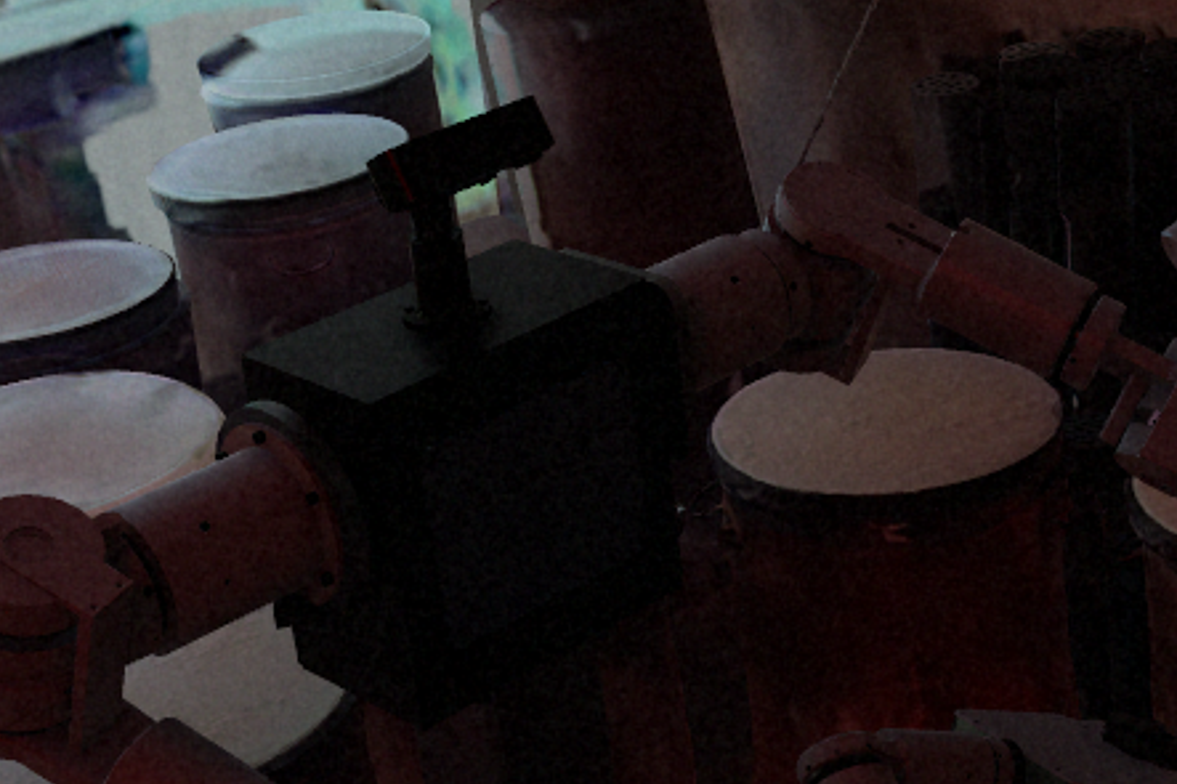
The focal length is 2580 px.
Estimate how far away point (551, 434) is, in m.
2.030
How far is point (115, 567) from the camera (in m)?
1.830
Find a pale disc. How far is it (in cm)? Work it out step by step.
Pixel: (997, 407)
Edges: (714, 421), (1059, 421)
Size in pixels = 1059 - 714 = 345 px
Real size ~ 38.5 cm
Depth = focal length * real size / size in pixels = 2580 * 38.5 / 345 = 287.9 cm
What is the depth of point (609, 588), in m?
2.118
